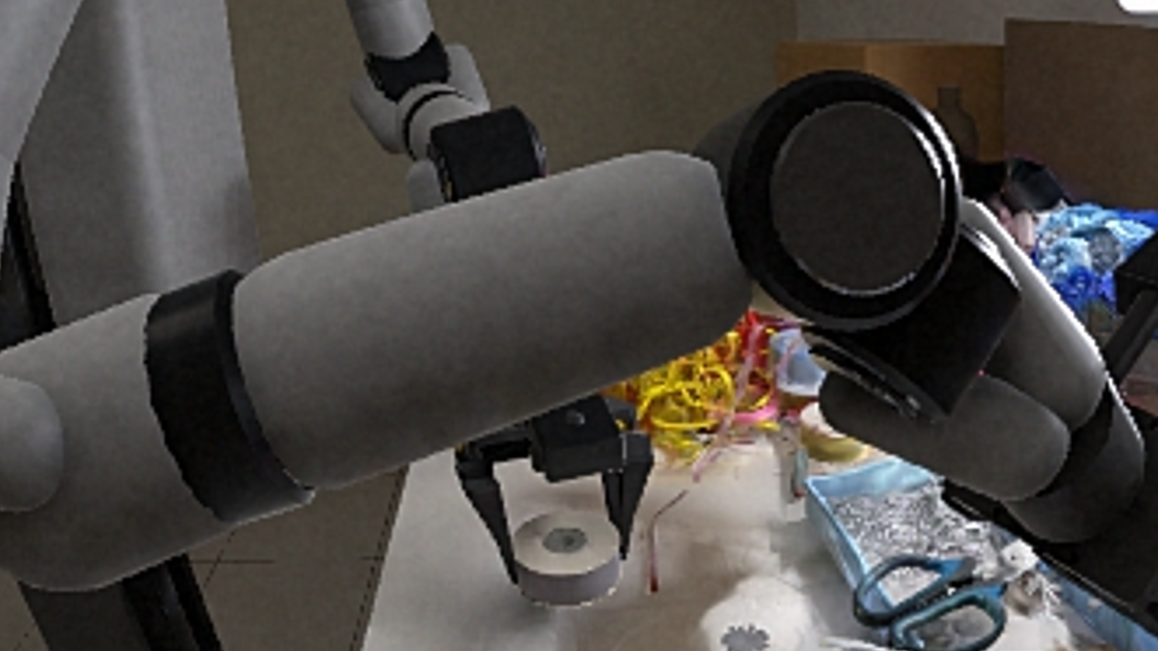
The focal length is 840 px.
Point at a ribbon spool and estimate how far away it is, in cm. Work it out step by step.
Pixel: (572, 565)
Opposite edges: (518, 563), (618, 555)
Apparent size = sqrt((618 - 518)**2 + (563 - 555)**2) = 100 px
Actual size ~ 6.1 cm
Depth = focal length * actual size / apparent size = 840 * 6.1 / 100 = 51.2 cm
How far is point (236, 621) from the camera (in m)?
1.617
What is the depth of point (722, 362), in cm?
78.5
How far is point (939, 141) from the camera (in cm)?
19.2
